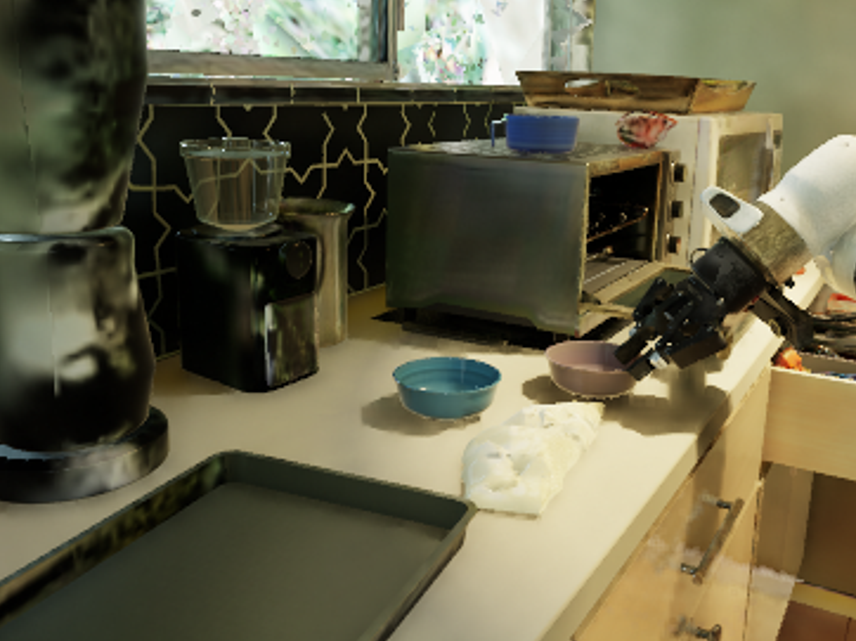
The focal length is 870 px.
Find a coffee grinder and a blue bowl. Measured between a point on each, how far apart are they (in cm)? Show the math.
Coffee grinder: pixel (223, 270), depth ≈ 95.8 cm
Blue bowl: pixel (469, 398), depth ≈ 89.0 cm
Offset in the image plane ≈ 30.4 cm
Depth offset = 95.8 - 89.0 = 6.8 cm
Total distance = sqrt(offset in the image plane^2 + depth offset^2) = sqrt(30.4^2 + 6.8^2) = 31.2 cm
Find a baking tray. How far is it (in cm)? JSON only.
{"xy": [138, 611], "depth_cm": 57.5}
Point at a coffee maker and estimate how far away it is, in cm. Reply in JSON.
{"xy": [57, 379], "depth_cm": 70.2}
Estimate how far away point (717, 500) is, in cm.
105.4
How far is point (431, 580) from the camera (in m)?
0.617
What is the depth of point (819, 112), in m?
1.995
